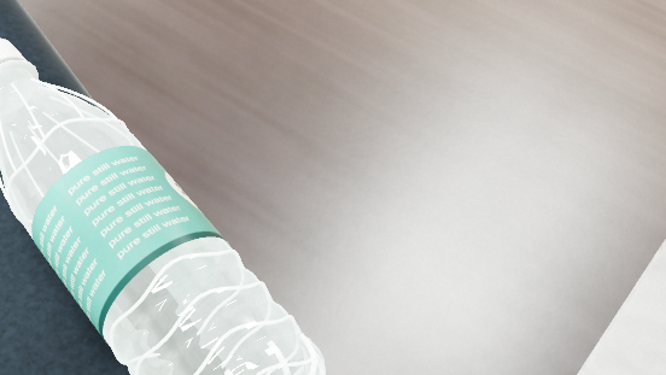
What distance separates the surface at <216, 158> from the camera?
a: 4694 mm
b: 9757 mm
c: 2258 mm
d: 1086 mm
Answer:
d
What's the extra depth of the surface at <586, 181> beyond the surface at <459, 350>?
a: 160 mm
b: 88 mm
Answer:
a
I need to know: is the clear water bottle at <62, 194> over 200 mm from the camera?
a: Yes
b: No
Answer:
a
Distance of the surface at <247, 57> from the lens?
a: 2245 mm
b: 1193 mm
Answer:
b
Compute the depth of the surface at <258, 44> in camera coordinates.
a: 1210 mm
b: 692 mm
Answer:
a
